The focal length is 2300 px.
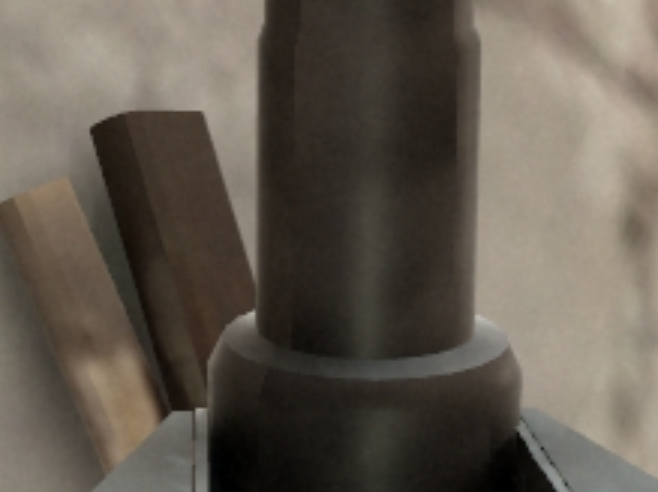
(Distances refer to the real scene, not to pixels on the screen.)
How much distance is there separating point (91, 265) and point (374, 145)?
0.606 ft

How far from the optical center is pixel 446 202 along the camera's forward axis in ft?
0.395

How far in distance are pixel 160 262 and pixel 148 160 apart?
14 mm

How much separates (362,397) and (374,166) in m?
0.012

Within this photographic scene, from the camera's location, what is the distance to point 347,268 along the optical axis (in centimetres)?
12.0

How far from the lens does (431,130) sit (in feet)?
0.390

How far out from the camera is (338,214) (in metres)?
0.119

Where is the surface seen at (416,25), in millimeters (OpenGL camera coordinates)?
(4, 11, -117)

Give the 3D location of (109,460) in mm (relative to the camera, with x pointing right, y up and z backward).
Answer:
(-28, -28, -298)

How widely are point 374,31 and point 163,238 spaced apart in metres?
0.186

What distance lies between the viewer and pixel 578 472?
0.116 metres

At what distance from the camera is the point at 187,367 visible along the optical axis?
299 mm

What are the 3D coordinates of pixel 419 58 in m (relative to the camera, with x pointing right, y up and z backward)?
(0.005, 0.010, -0.117)

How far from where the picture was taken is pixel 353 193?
119 mm

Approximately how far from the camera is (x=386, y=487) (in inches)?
4.72

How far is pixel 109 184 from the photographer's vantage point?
0.305 m
